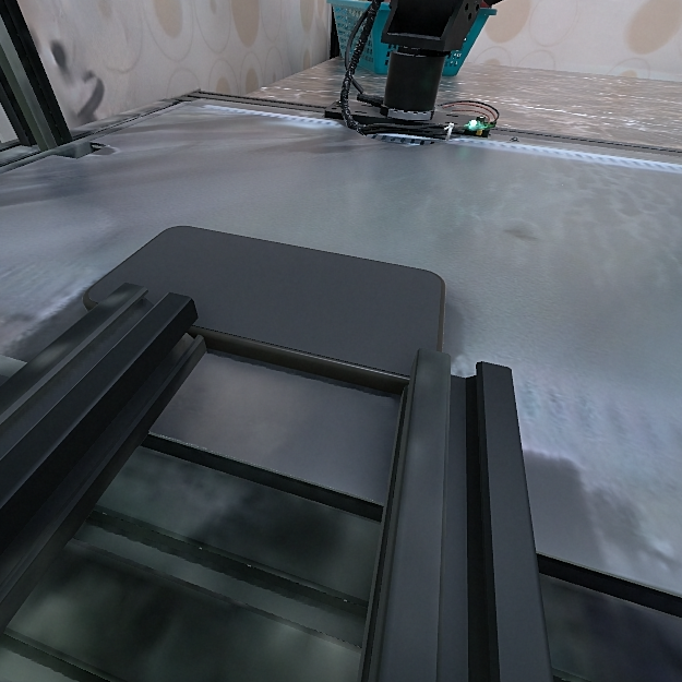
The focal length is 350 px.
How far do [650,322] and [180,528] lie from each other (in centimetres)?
22.8

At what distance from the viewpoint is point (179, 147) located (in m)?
0.330

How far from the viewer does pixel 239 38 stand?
604 mm

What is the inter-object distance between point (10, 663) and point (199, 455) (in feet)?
0.212

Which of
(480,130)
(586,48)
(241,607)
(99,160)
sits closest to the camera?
(241,607)

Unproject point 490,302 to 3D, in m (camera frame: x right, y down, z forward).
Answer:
(0.075, -0.018, 0.187)

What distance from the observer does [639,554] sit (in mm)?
103

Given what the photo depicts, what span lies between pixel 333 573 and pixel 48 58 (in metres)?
0.472

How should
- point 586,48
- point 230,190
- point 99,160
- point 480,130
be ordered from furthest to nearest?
point 586,48, point 480,130, point 99,160, point 230,190

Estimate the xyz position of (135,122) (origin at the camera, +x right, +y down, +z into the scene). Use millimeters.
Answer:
(-224, -234, 377)

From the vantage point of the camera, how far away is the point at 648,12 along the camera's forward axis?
0.917 metres

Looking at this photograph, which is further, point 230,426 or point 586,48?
point 586,48

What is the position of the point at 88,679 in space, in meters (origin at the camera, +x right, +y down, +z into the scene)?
(-0.061, 0.081, 0.076)

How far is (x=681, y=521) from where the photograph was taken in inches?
4.39

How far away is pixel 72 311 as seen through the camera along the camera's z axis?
0.507 feet

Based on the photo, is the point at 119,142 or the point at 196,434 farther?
the point at 119,142

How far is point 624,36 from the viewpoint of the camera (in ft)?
3.113

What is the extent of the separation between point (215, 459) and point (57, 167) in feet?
0.993

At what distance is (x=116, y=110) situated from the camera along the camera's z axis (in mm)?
396

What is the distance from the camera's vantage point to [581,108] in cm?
62.0

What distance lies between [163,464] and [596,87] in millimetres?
1066

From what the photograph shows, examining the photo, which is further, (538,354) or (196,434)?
(538,354)

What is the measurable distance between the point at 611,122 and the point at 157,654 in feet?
2.465
